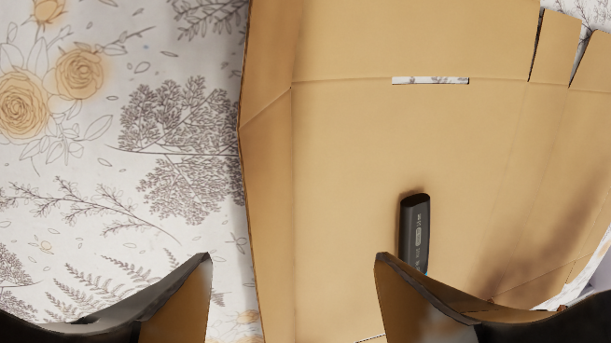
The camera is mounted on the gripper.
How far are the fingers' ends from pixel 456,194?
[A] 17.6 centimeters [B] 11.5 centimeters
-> A
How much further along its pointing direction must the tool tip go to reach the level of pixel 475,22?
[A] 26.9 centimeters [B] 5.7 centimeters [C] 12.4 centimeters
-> C
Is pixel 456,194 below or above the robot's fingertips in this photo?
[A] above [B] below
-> A
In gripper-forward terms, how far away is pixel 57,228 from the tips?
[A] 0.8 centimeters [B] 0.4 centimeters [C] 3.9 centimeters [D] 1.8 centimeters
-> C
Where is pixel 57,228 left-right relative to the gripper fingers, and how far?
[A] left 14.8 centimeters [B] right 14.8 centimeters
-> A
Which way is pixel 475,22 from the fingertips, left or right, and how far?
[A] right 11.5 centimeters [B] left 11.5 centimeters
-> A
